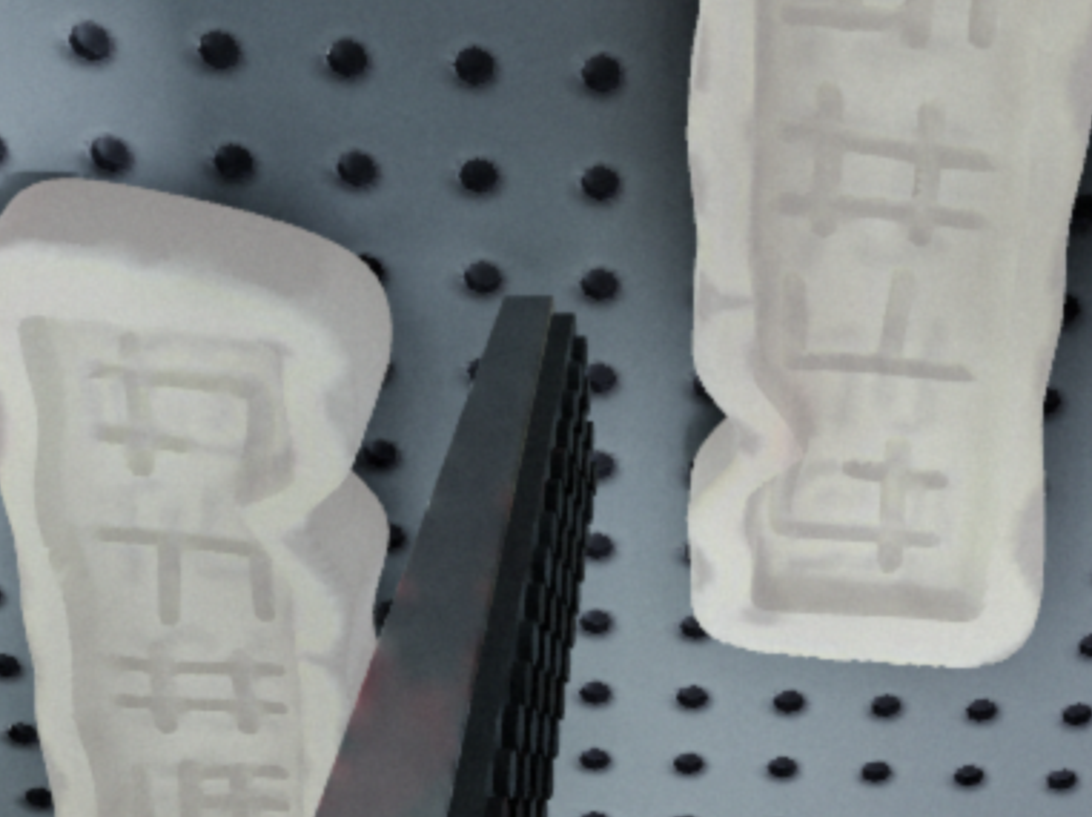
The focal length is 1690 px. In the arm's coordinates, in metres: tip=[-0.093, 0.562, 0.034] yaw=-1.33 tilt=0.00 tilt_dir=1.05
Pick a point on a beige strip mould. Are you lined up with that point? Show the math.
Beige strip mould: at (904, 302)
Where the gripper would land: (872, 261)
Offset right in the picture ~ 0.004 m
Offset up in the picture ~ -0.005 m
Picture right, in the arm's axes = (cos(yaw), sin(yaw)) = (cos(-1.33), sin(-1.33)) = (0.238, -0.971)
Picture up, in the arm's axes = (-sin(yaw), cos(yaw)) = (0.971, 0.238)
Move = offset right * picture right + offset up * picture up = 0.004 * (0.238, -0.971) + (-0.005) * (0.971, 0.238) = (-0.004, -0.005) m
Target = tip + move = (-0.093, 0.562) + (-0.004, -0.005) = (-0.097, 0.557) m
Distance to move = sqrt((-0.004)**2 + (-0.005)**2) = 0.006 m
Lined up (within 0.02 m)? 0.006 < 0.02, so yes
